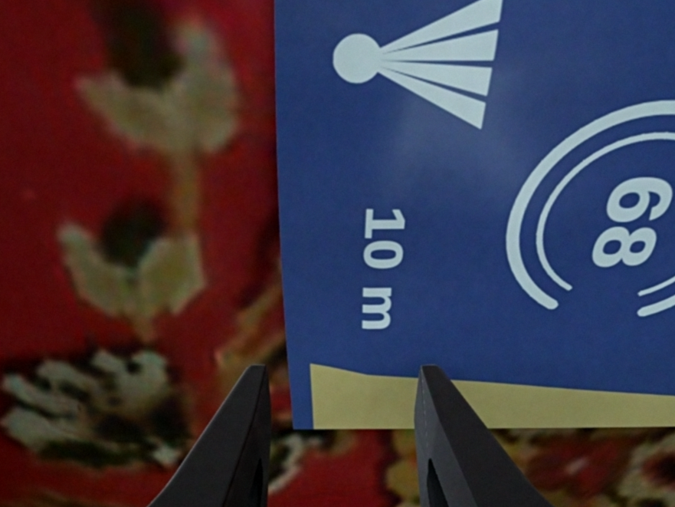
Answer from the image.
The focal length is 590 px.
[INFO] point (321,360) vs point (652,70) depth delta: 3.9 centimeters.
[INFO] further back: point (540,299) or point (552,77): Point (540,299).
[INFO] farther of point (574,393) and point (480,163): Point (574,393).
[INFO] distance from camera to point (530,294): 14.6 centimeters.
[INFO] straight-line distance point (480,163) to point (652,70): 3.7 centimeters.
[INFO] point (530,294) ↔ point (574,393) distance: 3.9 centimeters.
